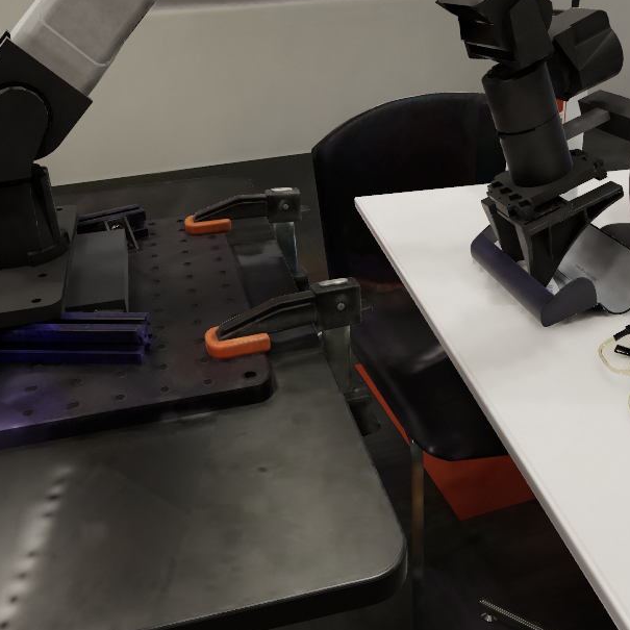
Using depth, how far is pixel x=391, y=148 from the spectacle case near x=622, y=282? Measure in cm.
It's about 58.1 centimetres.
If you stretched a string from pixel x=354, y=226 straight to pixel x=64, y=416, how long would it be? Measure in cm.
It's about 83.1 centimetres.
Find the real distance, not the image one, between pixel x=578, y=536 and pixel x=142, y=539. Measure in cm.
About 25.6 centimetres.
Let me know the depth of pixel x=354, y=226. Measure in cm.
Somewhere near 120.1 centimetres.
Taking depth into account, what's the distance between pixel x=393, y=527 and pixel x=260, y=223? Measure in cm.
roughly 41.0 centimetres
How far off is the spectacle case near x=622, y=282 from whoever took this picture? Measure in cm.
Roughly 69.9 centimetres.
